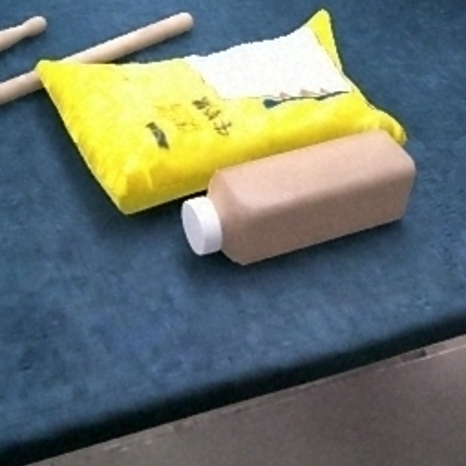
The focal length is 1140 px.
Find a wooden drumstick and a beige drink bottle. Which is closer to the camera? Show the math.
Wooden drumstick: pixel (116, 48), depth ~ 94.2 cm
Beige drink bottle: pixel (296, 187), depth ~ 79.2 cm
Compare the depths: 79.2 < 94.2
Answer: beige drink bottle
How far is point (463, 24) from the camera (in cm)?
103.8
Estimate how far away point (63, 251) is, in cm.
80.6
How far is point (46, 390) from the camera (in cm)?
72.6
